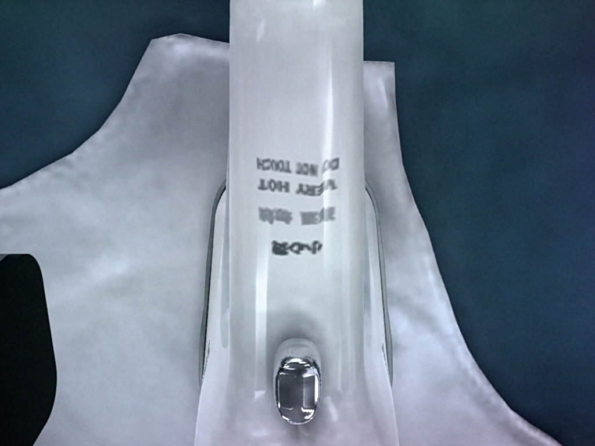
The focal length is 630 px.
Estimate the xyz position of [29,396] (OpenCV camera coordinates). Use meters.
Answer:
(-0.031, 0.020, 0.072)

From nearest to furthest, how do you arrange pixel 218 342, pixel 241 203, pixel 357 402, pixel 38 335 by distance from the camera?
pixel 38 335
pixel 241 203
pixel 357 402
pixel 218 342

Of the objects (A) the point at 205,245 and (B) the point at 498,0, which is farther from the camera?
(A) the point at 205,245

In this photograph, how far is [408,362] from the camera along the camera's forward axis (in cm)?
24.9

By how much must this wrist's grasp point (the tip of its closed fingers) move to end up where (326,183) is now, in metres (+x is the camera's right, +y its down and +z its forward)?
(0.002, -0.021, 0.058)

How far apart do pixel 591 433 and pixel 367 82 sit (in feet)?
0.581

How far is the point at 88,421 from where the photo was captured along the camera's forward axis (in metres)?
0.257

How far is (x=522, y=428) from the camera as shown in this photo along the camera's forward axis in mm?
260

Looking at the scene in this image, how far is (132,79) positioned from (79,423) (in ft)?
0.468

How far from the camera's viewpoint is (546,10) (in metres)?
0.207

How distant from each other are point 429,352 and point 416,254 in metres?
0.042

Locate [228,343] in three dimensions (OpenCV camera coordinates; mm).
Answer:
(-19, 33, 172)

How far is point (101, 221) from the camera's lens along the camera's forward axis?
0.228 meters

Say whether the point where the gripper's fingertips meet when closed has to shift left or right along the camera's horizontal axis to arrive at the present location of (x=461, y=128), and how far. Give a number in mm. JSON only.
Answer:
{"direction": "right", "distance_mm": 53}

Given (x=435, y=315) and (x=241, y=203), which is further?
(x=435, y=315)

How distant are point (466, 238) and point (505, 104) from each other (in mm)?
51

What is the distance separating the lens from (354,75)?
0.428 ft

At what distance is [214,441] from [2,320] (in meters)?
0.119

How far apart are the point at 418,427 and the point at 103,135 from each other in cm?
17.0

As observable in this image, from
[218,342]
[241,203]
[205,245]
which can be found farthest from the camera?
[205,245]

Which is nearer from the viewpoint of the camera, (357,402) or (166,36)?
(357,402)

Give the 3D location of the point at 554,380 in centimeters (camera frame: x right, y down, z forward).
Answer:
(10.4, 6.4, 25.5)

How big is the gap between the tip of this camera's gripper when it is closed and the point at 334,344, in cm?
7.8

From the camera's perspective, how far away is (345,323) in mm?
153

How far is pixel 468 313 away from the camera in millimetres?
245

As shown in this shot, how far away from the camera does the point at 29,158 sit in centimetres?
22.2

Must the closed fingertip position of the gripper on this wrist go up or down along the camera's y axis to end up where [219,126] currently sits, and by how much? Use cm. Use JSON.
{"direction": "up", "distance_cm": 4.6}
